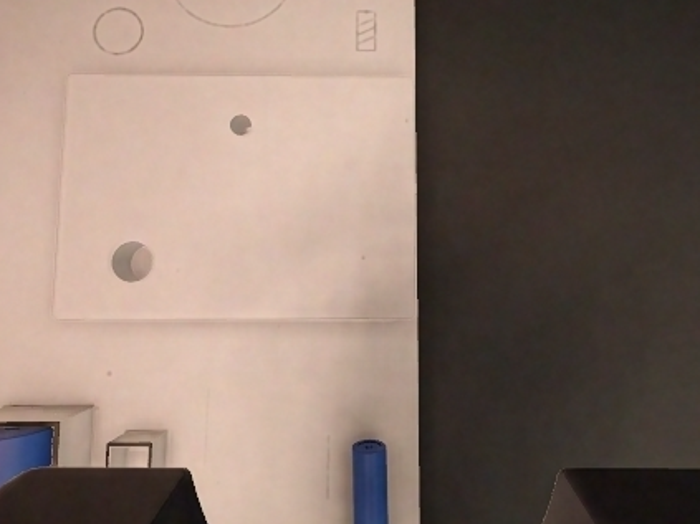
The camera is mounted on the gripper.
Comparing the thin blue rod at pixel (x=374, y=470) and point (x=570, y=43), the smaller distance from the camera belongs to the thin blue rod at pixel (x=374, y=470).
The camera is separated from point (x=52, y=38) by 19.5 centimetres.
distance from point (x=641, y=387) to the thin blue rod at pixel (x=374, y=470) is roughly 12.9 centimetres
